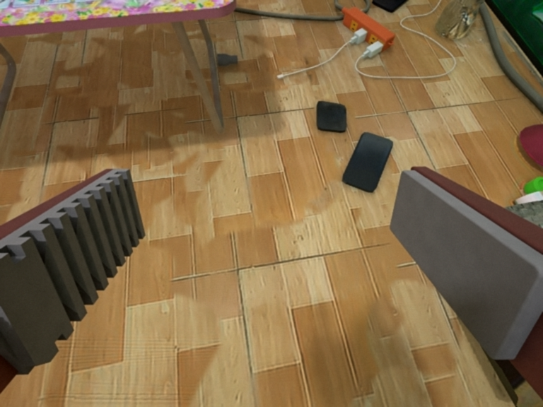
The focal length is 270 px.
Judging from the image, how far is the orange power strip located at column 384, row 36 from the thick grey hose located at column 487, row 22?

About 379 mm

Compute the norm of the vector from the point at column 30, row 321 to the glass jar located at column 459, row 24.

About 1112 mm

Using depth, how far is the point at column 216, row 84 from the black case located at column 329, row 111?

About 308 mm

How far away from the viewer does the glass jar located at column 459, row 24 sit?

About 805 mm

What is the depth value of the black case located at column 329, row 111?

About 704 mm

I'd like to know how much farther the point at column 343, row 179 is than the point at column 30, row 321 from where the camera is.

About 582 mm

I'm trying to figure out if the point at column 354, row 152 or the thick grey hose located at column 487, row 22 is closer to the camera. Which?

The point at column 354, row 152

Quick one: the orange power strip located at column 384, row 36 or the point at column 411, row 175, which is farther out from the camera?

The orange power strip located at column 384, row 36

